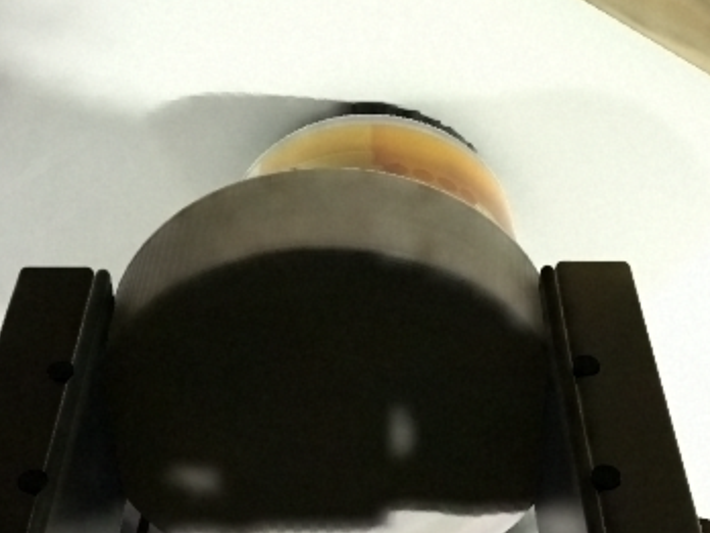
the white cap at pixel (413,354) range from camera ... 10.1 cm
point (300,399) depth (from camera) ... 10.4 cm
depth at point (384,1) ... 22.1 cm
